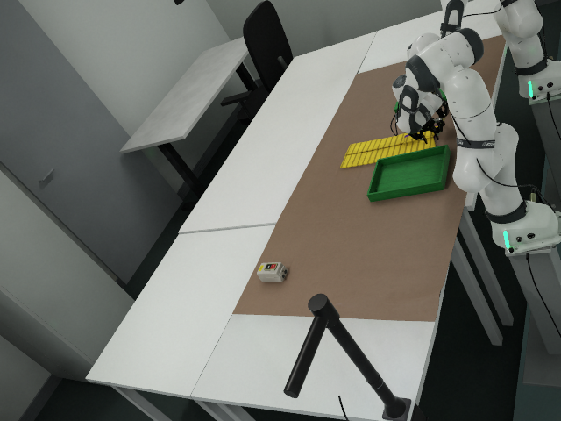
### How far is the spot at (540,92) from me, looking through this camera?
The spot at (540,92) sits about 7.3 feet away.

### Find the depth of the grey switch box near (280,270).
The grey switch box near (280,270) sits about 6.7 feet away.

### In three-dimensional space, how far apart are the spot at (481,346) and the grey switch box near (280,270)?
About 3.1 feet, straight-line.

### Could you estimate how far the spot at (546,387) is from the camera?
Maybe 6.7 feet.

### Work out how far the spot at (477,344) is from the camera's viewpoint.
Roughly 7.6 feet from the viewpoint.

